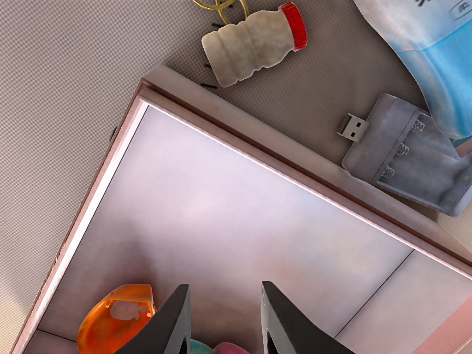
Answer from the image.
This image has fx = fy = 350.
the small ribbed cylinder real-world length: 1.8 inches.
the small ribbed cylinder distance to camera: 6.1 inches.
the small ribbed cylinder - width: 0.9 inches.
